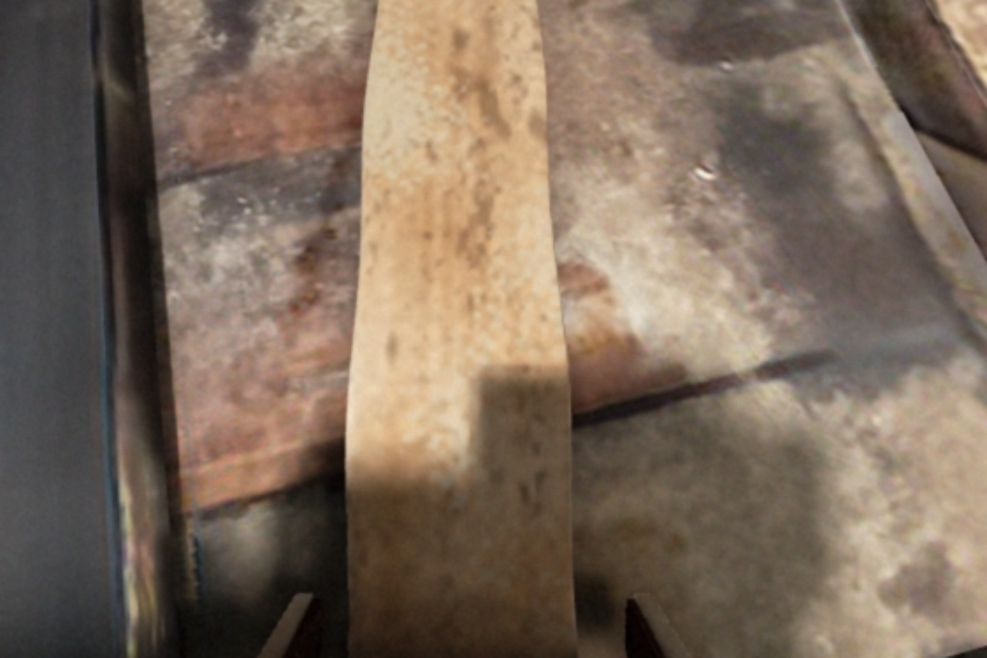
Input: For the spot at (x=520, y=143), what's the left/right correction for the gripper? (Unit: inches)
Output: 0.6 inches right, approximately.
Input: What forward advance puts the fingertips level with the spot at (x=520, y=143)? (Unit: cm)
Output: 2.9 centimetres or so.
